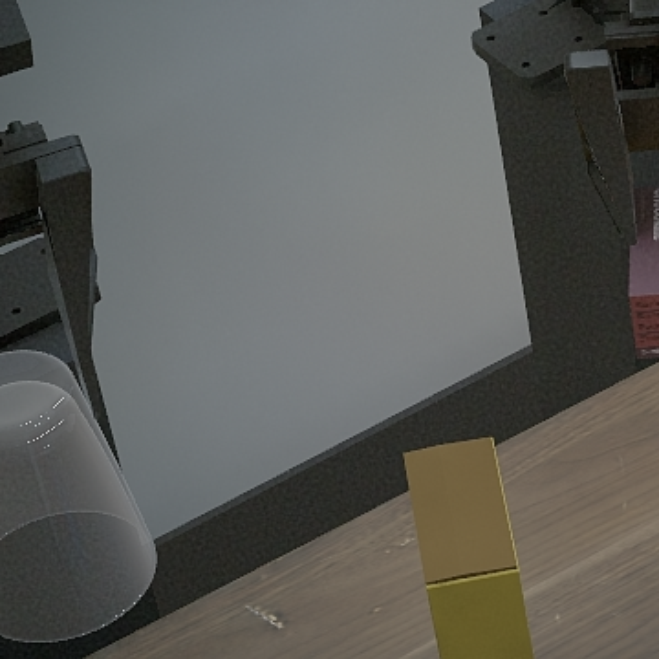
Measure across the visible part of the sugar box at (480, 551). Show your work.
Physical size ≈ 4.3 cm
Edge pixels: (421, 562), (514, 546)
Size in the image = sqrt((514 - 421)^2 + (562 - 546)^2) = 94 px
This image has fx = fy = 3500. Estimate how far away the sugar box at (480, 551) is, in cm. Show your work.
Distance = focal length * physical size / size in the image = 3500 * 4.3 / 94 = 160.1 cm
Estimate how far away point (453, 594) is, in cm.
159.7
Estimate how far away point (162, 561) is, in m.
3.06
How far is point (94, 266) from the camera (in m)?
1.50
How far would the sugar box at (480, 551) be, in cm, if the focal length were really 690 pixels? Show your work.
Distance = focal length * physical size / size in the image = 690 * 4.3 / 94 = 31.6 cm
